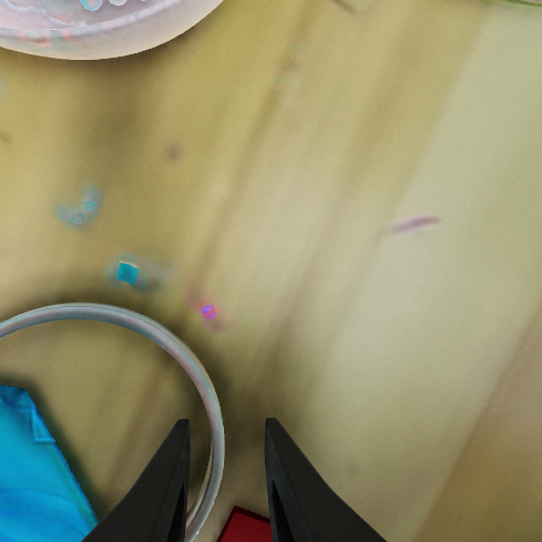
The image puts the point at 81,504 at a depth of 100 mm.
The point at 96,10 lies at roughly 71 mm from the camera.
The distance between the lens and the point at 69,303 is 87 mm.
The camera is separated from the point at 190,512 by 103 mm.
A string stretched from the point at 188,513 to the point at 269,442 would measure 37 mm.
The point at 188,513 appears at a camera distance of 103 mm.
